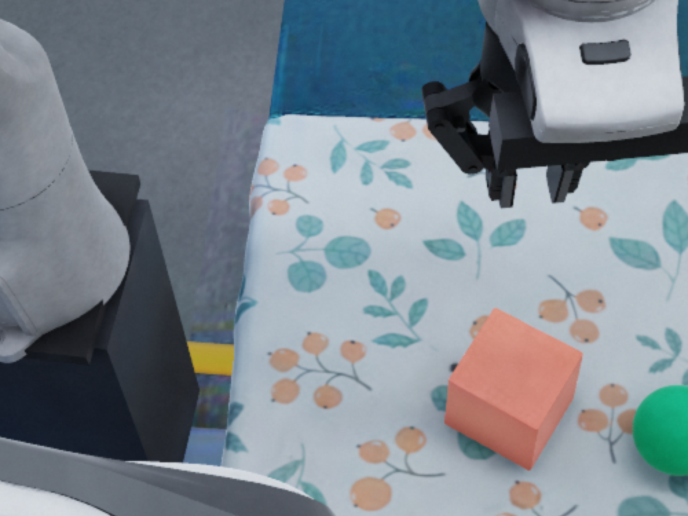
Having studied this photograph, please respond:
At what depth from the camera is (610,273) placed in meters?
1.060

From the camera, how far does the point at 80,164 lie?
3.244 ft

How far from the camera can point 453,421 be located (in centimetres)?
98.3

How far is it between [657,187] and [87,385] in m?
0.483

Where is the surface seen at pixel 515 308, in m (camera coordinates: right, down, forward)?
(0.130, 0.039, 1.046)

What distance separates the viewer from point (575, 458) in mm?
976

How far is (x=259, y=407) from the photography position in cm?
100.8

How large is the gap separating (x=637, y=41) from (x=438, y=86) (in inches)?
5.67

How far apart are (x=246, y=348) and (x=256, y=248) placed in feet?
0.298

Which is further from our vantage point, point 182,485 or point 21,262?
point 21,262

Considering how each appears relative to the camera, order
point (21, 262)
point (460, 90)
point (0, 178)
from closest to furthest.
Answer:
point (460, 90) → point (0, 178) → point (21, 262)

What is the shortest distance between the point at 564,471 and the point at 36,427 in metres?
0.471

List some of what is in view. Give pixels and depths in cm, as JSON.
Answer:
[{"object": "orange cube block", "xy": [518, 377], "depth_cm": 93.7}, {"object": "green ball", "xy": [681, 442], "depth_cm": 92.1}]

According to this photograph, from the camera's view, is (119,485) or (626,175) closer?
(119,485)

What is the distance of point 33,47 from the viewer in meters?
0.899

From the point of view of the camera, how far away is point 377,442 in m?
0.989

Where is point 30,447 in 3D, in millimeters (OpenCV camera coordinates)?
(-83, 50, 367)

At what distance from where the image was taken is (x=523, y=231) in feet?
3.557
